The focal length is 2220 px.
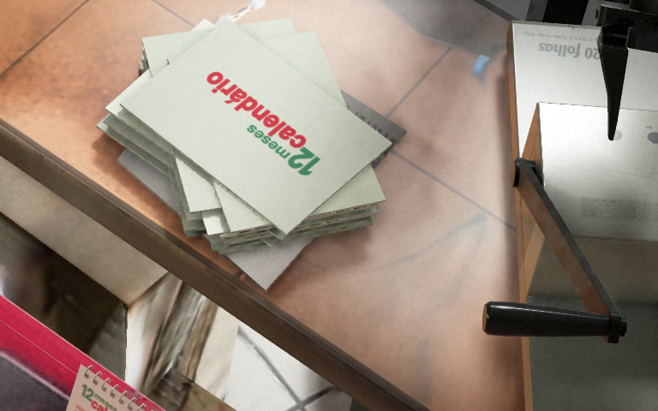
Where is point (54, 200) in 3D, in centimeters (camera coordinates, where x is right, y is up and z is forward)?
(-31.0, 0.5, 250.3)

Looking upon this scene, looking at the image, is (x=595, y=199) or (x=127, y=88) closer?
(x=595, y=199)

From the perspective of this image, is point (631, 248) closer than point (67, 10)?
Yes

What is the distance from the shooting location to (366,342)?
1.877 m

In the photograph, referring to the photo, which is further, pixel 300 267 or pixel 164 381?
pixel 164 381

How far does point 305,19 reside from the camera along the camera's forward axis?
208.3 cm

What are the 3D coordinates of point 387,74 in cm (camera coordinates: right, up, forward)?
(5.4, 12.1, 205.3)

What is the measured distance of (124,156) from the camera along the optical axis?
1961 millimetres

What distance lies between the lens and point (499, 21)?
210.6 centimetres

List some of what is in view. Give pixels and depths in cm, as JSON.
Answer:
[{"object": "light grey rectangular sheet", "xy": [277, 262], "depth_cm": 191.1}, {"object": "white desk calendar", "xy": [100, 392], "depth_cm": 165.6}, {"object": "thin calendar slab", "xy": [321, 142], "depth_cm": 193.8}]

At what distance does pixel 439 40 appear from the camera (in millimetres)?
2084

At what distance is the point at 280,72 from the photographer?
6.498 feet

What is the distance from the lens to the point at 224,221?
6.206 feet

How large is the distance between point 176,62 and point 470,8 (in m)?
0.309

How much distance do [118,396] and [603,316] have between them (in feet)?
1.213

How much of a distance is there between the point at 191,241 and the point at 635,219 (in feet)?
1.273

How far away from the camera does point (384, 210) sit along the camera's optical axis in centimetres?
196.1

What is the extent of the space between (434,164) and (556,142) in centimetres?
18.6
